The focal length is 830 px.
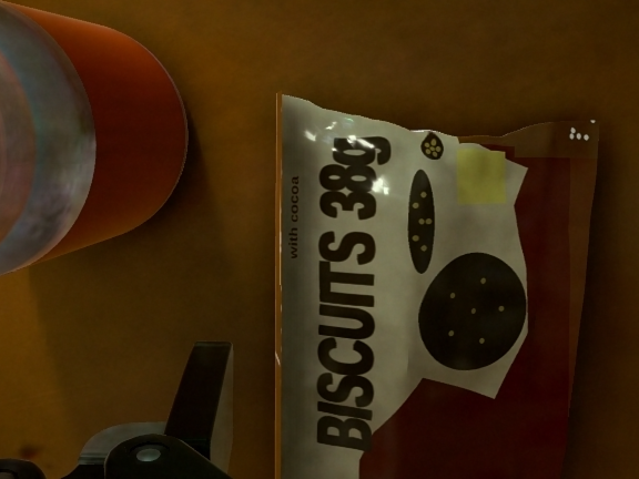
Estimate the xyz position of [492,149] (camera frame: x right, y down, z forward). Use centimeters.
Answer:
(3.8, -2.0, 18.1)

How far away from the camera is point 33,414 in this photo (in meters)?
0.229

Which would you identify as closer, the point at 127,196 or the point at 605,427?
the point at 127,196

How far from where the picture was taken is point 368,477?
17.6 centimetres

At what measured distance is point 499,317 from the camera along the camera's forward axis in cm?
18.0

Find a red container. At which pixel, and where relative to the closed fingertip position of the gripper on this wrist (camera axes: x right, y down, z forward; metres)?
(94, 177), offset (-0.068, -0.037, -0.017)

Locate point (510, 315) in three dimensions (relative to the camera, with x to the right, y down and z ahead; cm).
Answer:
(4.2, 1.7, 18.1)

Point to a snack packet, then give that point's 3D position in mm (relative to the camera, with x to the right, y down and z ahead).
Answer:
(435,295), at (24, 12, 171)

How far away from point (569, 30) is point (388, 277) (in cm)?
7.5

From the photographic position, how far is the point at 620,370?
0.201 metres

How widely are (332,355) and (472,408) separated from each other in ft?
0.107

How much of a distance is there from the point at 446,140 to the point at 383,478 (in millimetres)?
73

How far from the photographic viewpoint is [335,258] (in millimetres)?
175

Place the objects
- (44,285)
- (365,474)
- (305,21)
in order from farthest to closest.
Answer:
1. (44,285)
2. (305,21)
3. (365,474)

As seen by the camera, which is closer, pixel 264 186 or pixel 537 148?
pixel 537 148

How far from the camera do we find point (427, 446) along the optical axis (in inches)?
6.86

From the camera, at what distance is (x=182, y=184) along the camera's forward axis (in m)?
0.213

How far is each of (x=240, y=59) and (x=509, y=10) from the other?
66 millimetres

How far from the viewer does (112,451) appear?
4.50 inches
